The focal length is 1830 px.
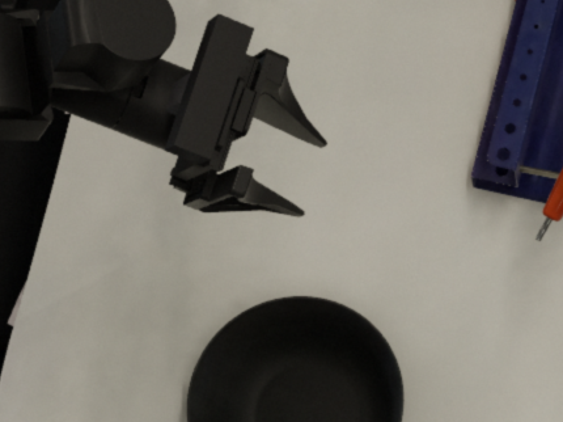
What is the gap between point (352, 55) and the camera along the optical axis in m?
1.547

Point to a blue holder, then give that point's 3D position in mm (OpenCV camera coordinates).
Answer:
(536, 101), at (201, -86, 1445)

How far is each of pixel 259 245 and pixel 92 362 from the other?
168 millimetres

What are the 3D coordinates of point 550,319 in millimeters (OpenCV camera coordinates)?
(215, 86, 1458)

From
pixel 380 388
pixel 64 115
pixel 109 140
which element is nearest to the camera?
pixel 380 388

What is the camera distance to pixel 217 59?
1.163 meters

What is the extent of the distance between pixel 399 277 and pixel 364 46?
7.99 inches

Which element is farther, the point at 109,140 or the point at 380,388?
the point at 109,140

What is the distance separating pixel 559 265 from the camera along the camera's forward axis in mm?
1468

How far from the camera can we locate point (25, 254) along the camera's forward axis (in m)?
2.275

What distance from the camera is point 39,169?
7.554ft

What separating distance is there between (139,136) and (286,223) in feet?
0.995

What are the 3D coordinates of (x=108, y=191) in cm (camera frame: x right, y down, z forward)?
(-14.7, -1.6, 155.2)

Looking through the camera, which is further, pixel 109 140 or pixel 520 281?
pixel 109 140

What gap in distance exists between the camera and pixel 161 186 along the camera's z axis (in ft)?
5.069

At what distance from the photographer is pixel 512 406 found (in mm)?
1444

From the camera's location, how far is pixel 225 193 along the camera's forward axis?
1217 millimetres

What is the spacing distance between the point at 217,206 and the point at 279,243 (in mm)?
217

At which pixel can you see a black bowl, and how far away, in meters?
[276, 389], 1.477 meters
